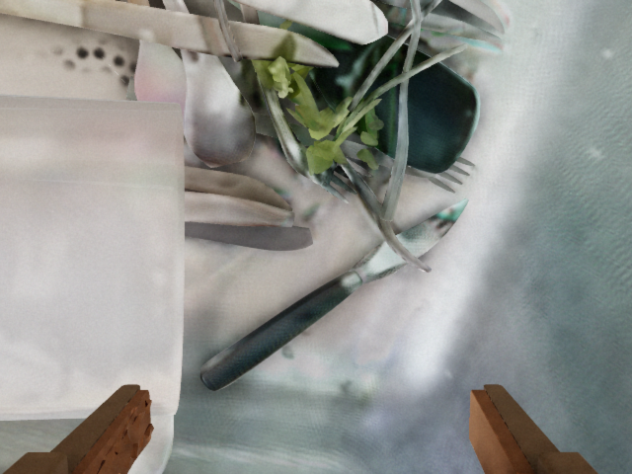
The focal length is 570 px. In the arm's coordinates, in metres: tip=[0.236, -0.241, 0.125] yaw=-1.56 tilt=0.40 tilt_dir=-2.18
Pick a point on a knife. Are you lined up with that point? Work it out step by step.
Knife: at (260, 349)
Spot straight below the gripper: (213, 194)
Gap right in the image ≈ 0.018 m
Gap up in the image ≈ -0.092 m
Image right, in the arm's axes = (cos(yaw), sin(yaw)) = (cos(-1.56), sin(-1.56)) = (0.011, -1.000)
Image up, in the arm's axes = (-sin(yaw), cos(yaw)) = (1.000, 0.011)
Move = gap right × image right + gap up × image up = 0.018 × (0.011, -1.000) + (-0.092) × (1.000, 0.011) = (-0.092, -0.019) m
Goal = tip + move = (0.236, -0.241) + (-0.092, -0.019) = (0.144, -0.260) m
Length of the move = √((-0.092)² + (-0.019)²) = 0.094 m
Lined up (within 0.02 m)? 0.094 ≥ 0.02, so no
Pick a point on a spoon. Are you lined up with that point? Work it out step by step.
Spoon: at (218, 113)
Spot straight below the gripper: (213, 194)
Gap right in the image ≈ 0.005 m
Gap up in the image ≈ 0.039 m
Image right, in the arm's axes = (cos(yaw), sin(yaw)) = (cos(-1.56), sin(-1.56)) = (0.011, -1.000)
Image up, in the arm's axes = (-sin(yaw), cos(yaw)) = (1.000, 0.011)
Move = gap right × image right + gap up × image up = 0.005 × (0.011, -1.000) + 0.039 × (1.000, 0.011) = (0.039, -0.005) m
Goal = tip + move = (0.236, -0.241) + (0.039, -0.005) = (0.275, -0.246) m
Length of the move = √(0.039² + (-0.005)²) = 0.039 m
Lined up (within 0.02 m)? 0.039 ≥ 0.02, so no
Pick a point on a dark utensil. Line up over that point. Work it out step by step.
Dark utensil: at (427, 108)
Spot straight below the gripper: (213, 194)
Gap right in the image ≈ 0.116 m
Gap up in the image ≈ 0.035 m
Image right, in the arm's axes = (cos(yaw), sin(yaw)) = (cos(-1.56), sin(-1.56)) = (0.011, -1.000)
Image up, in the arm's axes = (-sin(yaw), cos(yaw)) = (1.000, 0.011)
Move = gap right × image right + gap up × image up = 0.116 × (0.011, -1.000) + 0.035 × (1.000, 0.011) = (0.036, -0.116) m
Goal = tip + move = (0.236, -0.241) + (0.036, -0.116) = (0.272, -0.357) m
Length of the move = √(0.036² + (-0.116)²) = 0.121 m
Lined up before the move (within 0.02 m)? 0.121 ≥ 0.02, so no
